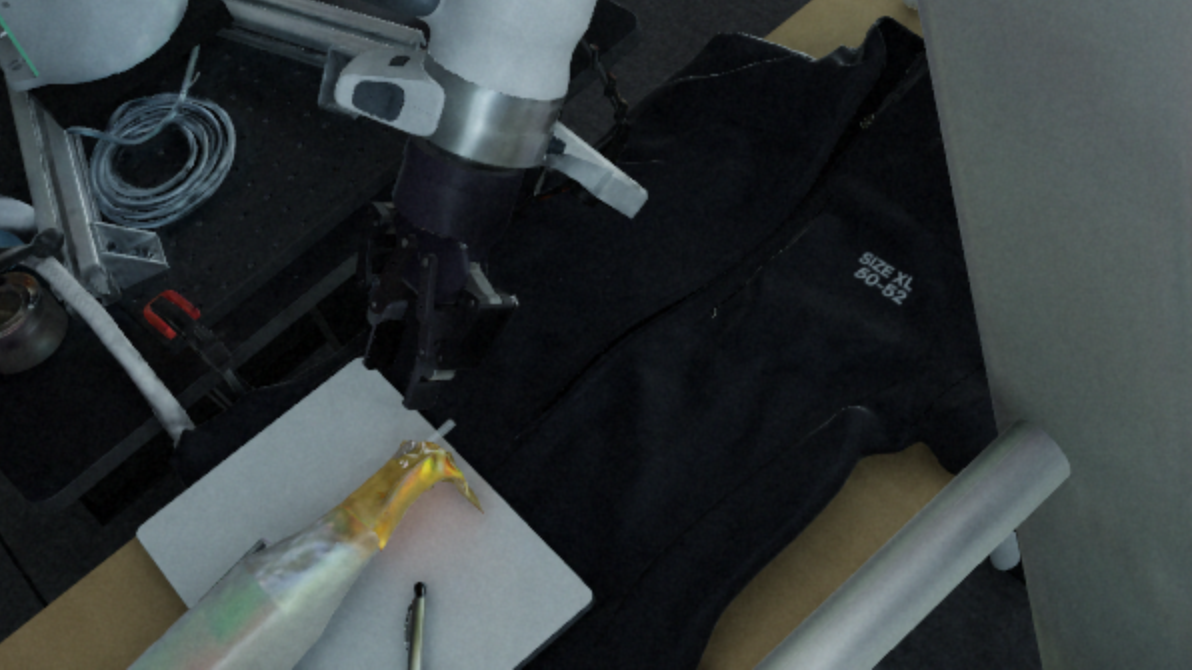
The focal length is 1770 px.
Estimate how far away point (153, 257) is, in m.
1.369
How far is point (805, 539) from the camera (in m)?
1.140
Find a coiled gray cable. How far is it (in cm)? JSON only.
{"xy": [189, 201], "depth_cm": 139.1}
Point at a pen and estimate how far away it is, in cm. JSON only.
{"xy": [413, 661], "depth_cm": 110.8}
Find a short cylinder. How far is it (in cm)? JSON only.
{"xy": [19, 331], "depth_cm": 131.8}
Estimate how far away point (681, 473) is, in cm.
116.0
